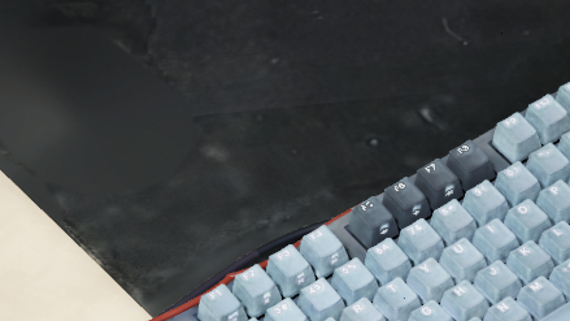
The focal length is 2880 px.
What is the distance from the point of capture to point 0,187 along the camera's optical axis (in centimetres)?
141.8

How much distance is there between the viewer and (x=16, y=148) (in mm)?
1432

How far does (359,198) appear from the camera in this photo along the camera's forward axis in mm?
1389

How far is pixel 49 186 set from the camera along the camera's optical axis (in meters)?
1.411

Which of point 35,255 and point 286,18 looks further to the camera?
point 286,18

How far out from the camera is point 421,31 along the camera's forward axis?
1.469m

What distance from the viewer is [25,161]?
1425 millimetres

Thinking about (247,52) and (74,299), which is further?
(247,52)

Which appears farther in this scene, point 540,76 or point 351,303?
point 540,76

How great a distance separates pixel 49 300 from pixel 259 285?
0.383 ft

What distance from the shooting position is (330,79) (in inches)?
57.06

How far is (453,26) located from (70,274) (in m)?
0.245

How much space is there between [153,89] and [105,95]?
0.080 feet

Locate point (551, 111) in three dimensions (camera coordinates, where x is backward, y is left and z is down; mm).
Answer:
(-1367, -126, -23)

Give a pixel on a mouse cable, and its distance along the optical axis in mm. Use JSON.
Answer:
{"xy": [185, 306], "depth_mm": 1305}

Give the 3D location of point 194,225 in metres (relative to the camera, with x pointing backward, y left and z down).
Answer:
(-1.385, 0.044, 0.031)

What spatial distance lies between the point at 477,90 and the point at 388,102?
0.044m

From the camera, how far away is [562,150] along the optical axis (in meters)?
1.357
